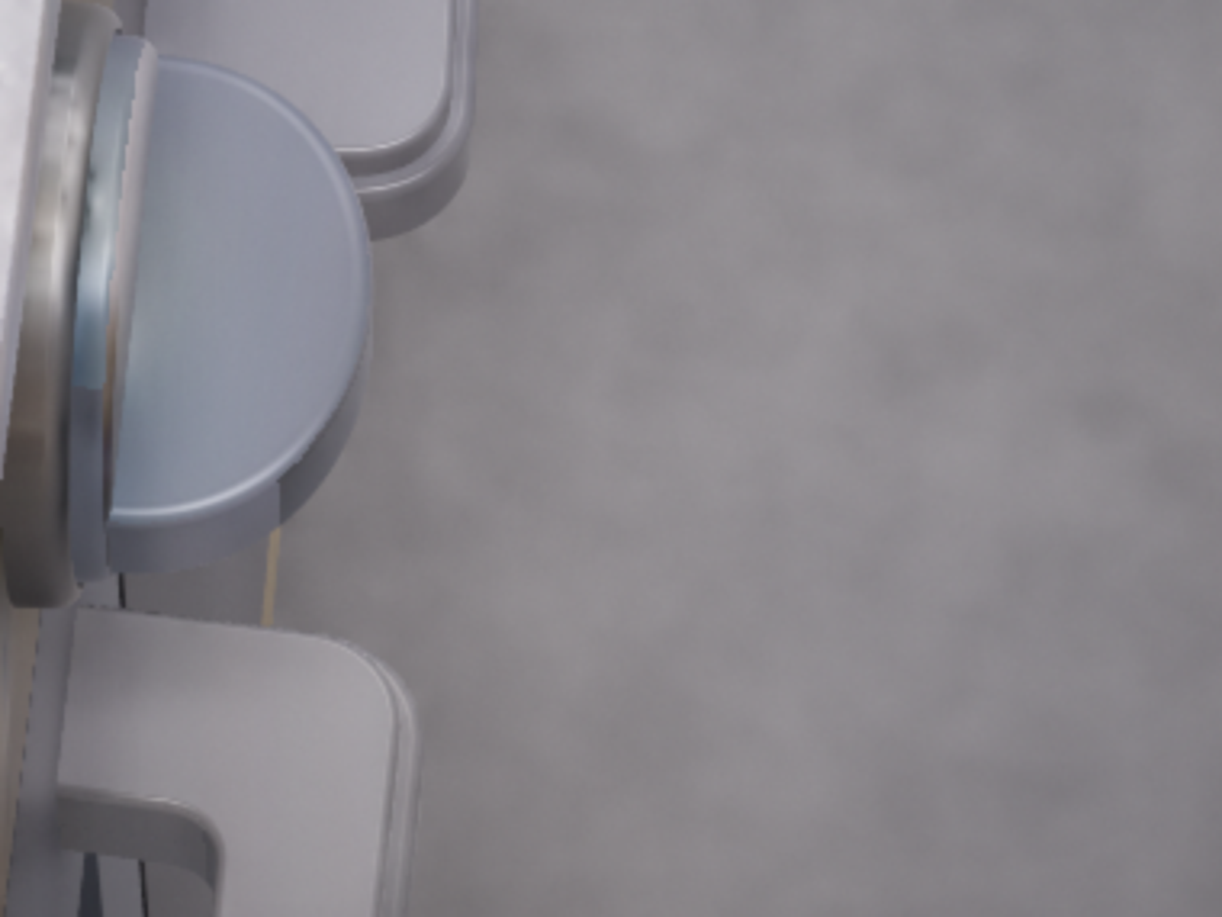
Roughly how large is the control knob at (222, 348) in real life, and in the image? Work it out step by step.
Real span ≈ 4.6 cm
Edge pixels: (211, 562), (238, 70)
Apparent span = √((238 − 211)² + (562 − 70)²) = 493 px
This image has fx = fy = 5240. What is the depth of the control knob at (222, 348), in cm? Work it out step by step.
Depth = focal length × real span ÷ apparent span = 5240 × 4.6 ÷ 493 = 48.9 cm
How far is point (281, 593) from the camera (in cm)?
107.5
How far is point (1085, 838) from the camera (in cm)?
106.4
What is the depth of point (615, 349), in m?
1.110
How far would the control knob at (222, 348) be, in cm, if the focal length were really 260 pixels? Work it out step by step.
Depth = focal length × real span ÷ apparent span = 260 × 4.6 ÷ 493 = 2.4 cm
